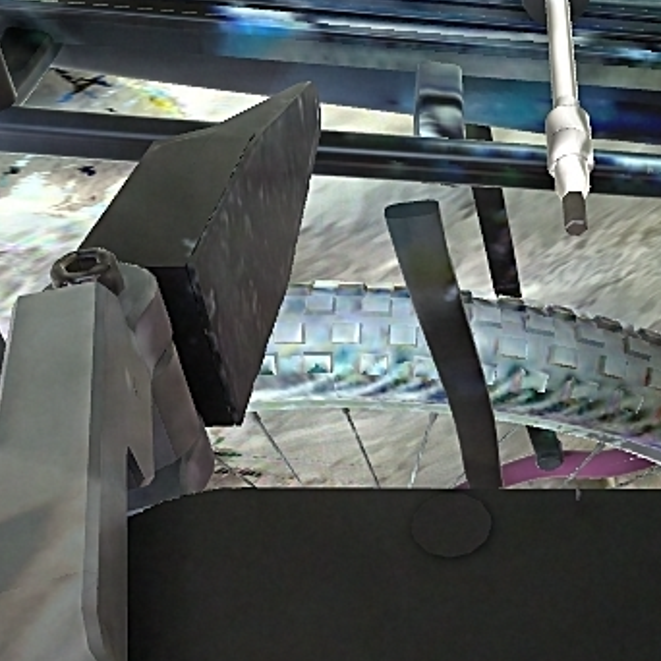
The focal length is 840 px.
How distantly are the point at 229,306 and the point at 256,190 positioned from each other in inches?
0.66

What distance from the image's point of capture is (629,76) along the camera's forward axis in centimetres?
21.4

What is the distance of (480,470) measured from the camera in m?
0.29

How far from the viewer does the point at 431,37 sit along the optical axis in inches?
8.34

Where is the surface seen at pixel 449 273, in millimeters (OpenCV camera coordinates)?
(31, -15, 210)

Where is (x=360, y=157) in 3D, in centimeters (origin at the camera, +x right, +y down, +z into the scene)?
(0.7, -3.7, 18.2)

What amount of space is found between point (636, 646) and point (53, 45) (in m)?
0.22

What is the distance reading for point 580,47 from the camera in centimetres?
20.9

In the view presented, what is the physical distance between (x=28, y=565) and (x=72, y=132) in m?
0.16

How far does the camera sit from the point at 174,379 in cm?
7.7

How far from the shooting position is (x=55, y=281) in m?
0.07

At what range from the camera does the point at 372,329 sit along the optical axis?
1.090ft

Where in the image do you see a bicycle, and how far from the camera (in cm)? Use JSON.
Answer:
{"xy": [478, 24], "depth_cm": 21.7}

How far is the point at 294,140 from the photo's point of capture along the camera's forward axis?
4.52 inches
